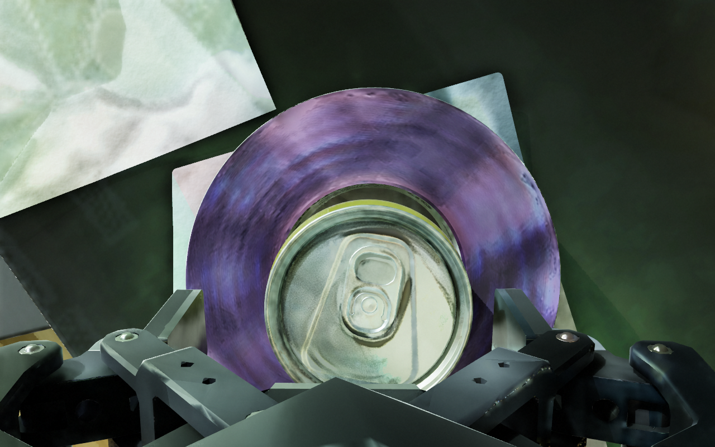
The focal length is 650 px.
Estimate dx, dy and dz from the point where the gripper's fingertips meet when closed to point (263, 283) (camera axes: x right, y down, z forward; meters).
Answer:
(-0.036, -0.002, 0.061)

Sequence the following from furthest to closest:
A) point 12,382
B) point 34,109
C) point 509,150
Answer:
point 34,109, point 509,150, point 12,382

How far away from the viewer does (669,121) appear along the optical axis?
1.028ft

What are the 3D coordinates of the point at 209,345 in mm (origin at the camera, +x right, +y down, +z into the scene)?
(-61, 50, 269)

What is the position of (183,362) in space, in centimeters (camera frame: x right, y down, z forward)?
(-3.4, 2.7, 12.6)

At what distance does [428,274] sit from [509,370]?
0.168 ft

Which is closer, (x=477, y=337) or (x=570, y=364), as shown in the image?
(x=570, y=364)

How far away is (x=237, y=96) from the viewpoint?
0.31 metres

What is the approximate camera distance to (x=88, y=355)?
152mm

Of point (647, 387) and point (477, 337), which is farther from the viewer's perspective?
point (477, 337)

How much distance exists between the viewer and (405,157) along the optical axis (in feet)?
0.87

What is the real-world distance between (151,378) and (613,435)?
0.324ft

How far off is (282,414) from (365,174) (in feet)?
0.66

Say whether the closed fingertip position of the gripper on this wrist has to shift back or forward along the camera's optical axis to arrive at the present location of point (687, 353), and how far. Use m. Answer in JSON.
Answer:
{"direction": "back", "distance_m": 0.067}

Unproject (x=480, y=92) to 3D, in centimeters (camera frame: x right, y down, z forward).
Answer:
(5.8, -6.1, 30.6)

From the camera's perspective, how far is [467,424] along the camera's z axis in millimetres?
104

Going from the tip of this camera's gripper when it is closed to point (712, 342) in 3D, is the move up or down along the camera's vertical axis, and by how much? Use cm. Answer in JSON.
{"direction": "down", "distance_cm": 3.2}

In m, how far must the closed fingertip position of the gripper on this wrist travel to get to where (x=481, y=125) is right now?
0.10

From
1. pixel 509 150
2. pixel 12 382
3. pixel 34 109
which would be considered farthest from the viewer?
pixel 34 109

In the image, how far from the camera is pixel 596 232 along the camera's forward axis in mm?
315

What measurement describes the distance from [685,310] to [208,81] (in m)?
0.25

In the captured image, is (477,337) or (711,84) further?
(711,84)

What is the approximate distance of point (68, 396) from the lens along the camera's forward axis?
140 mm

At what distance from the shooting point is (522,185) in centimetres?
26.6

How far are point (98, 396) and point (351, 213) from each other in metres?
0.07

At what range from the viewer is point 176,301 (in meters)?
0.18

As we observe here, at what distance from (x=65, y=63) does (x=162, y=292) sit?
116mm
